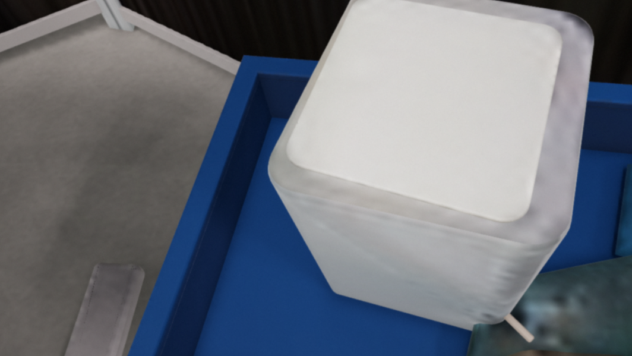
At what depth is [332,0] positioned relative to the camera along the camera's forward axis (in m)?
0.663

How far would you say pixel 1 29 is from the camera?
1.075m

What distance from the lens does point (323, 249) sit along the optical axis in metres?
0.309

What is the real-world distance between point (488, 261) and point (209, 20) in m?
0.744

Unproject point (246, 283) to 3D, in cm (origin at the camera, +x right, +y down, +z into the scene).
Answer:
(-4.8, 7.3, 40.3)

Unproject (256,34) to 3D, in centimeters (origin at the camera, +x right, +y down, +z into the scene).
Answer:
(-8.7, -20.8, 83.8)

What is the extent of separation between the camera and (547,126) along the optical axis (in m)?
0.248

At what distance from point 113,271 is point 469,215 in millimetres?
688

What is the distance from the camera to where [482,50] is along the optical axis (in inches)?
10.77

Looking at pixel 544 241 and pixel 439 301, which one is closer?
pixel 544 241

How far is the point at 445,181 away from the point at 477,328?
0.464 feet

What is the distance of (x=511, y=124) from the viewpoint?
0.817 ft

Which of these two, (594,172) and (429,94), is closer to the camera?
(429,94)

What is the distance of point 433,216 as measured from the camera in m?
0.234

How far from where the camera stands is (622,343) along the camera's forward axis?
0.320 meters

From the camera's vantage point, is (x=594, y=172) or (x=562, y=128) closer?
(x=562, y=128)

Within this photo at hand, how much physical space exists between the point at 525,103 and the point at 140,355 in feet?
0.798
